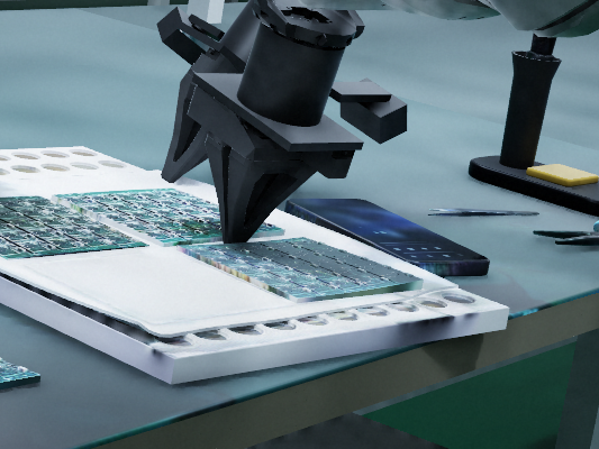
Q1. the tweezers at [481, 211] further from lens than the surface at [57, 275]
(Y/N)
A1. Y

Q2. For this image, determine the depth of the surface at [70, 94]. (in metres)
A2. 1.9 m

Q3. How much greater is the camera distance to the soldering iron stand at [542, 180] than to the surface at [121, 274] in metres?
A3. 0.5 m

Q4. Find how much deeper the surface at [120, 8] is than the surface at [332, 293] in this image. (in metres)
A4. 1.2 m

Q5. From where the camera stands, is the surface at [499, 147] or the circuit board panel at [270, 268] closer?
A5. the circuit board panel at [270, 268]

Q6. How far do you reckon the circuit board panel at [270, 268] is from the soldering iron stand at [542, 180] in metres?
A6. 0.5 m

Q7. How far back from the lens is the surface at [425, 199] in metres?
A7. 1.7 m

